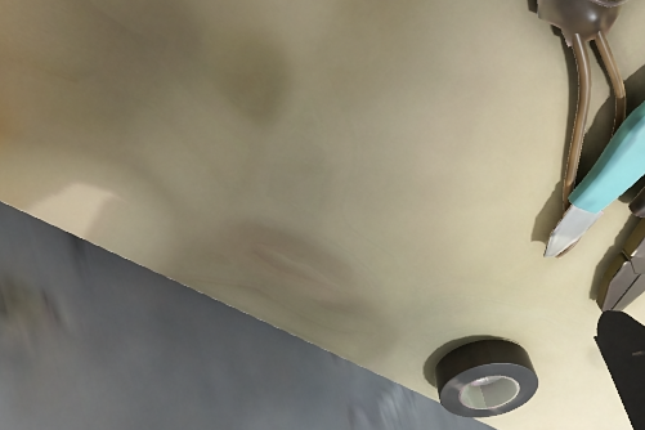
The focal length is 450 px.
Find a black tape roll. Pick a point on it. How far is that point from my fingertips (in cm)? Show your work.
Where the fingertips would meet: pixel (291, 280), depth ~ 8.3 cm
Black tape roll: pixel (462, 384), depth ~ 29.3 cm
Ahead = object depth - fingertip depth = 29.3 - 8.3 = 21.0 cm
Right of the fingertips ~ 8.1 cm
Down from the fingertips ~ 8.5 cm
Distance = sqrt(ahead**2 + right**2 + down**2) = sqrt(21.0**2 + 8.1**2 + 8.5**2) = 24.1 cm
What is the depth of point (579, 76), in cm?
18.1
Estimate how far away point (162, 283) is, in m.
0.296
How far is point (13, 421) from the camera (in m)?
0.207
